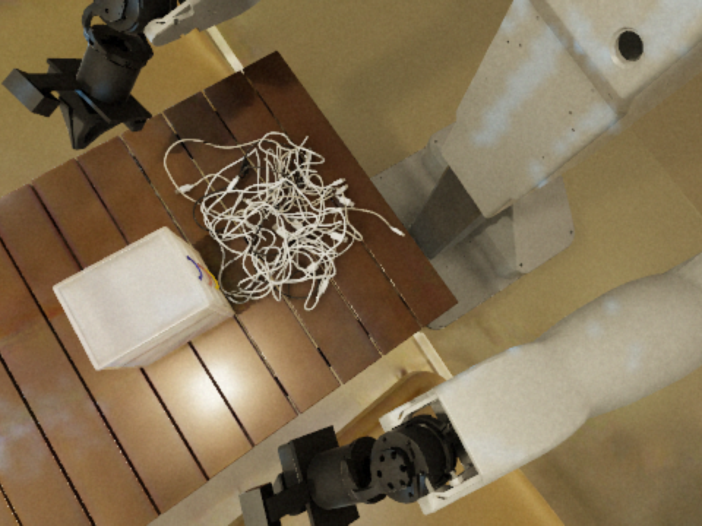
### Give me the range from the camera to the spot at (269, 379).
74.5 cm.

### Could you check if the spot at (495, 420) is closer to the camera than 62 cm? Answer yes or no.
Yes.

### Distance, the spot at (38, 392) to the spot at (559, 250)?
122.0 cm.

